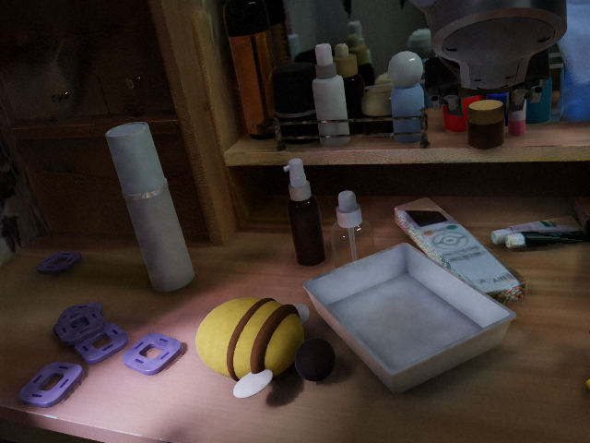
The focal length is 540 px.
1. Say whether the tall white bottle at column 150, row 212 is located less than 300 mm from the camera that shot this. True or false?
False.
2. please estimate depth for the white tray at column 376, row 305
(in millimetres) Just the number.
499
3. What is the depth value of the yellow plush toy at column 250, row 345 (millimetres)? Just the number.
413
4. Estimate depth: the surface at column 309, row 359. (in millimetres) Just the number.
411
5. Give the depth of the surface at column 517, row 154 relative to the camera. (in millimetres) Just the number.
528
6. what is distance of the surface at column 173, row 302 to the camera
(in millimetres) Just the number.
562
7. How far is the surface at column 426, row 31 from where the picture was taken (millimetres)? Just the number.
588
